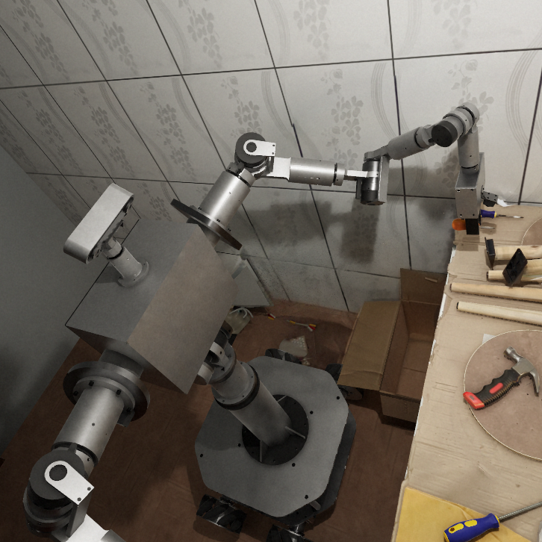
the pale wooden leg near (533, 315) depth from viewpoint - 101.8 centimeters
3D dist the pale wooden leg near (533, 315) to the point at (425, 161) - 50.8 centimeters
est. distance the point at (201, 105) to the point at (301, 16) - 46.8 centimeters
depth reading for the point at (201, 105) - 142.2 centimeters
